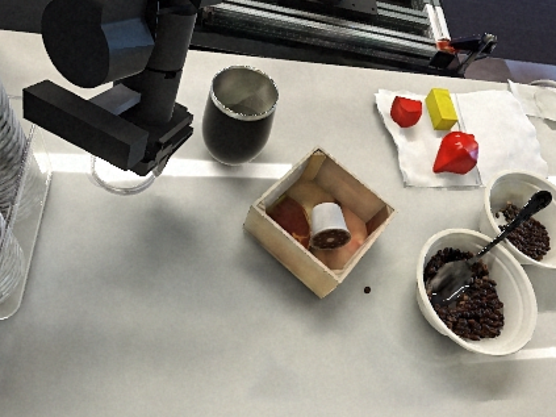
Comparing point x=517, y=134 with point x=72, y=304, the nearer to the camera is point x=72, y=304.
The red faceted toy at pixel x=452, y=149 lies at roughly 612 millimetres from the camera.
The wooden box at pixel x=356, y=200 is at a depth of 541 millimetres.
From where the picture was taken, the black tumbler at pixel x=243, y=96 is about 536 millimetres away.
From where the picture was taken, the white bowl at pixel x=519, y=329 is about 492 millimetres away.
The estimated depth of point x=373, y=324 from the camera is 499 millimetres.
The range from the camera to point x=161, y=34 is 319 millimetres.
